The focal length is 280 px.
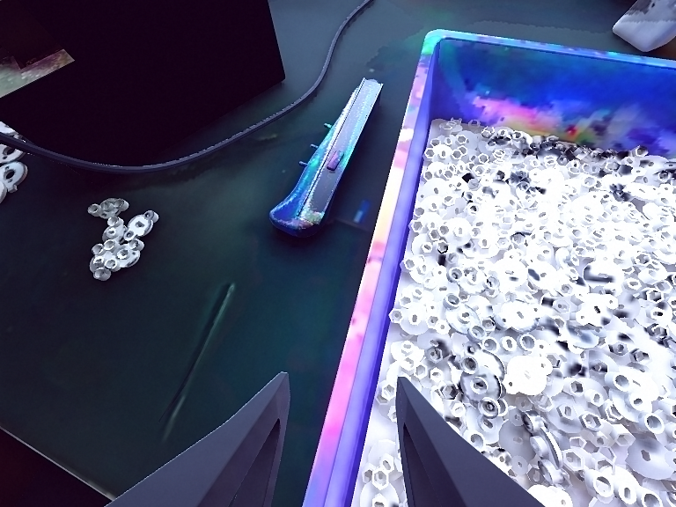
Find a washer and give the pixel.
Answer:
[9, 166]

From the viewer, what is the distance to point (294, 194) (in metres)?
0.206

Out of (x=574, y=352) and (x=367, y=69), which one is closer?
(x=574, y=352)

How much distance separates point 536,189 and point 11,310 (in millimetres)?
384

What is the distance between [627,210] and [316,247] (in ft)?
0.698

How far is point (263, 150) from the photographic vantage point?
24.2 centimetres

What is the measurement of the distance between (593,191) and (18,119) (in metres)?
0.375

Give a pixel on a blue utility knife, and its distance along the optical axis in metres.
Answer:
[321,169], 0.212 metres

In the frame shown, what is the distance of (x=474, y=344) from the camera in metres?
0.146

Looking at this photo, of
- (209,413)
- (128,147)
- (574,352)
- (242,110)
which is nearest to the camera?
(574,352)

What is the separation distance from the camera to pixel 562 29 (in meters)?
0.278

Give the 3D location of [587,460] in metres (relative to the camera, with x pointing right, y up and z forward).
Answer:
(0.121, -0.100, 0.136)

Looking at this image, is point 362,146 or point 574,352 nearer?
point 574,352

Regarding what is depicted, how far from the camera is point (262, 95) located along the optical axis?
0.265 metres

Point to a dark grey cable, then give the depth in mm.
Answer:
(138, 171), 172 mm

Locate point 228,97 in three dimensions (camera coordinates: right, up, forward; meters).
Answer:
(-0.096, 0.136, 0.245)

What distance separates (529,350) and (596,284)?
0.214ft

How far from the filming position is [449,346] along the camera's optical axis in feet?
0.500

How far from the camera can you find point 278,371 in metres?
0.180

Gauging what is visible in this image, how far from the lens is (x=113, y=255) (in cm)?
20.8
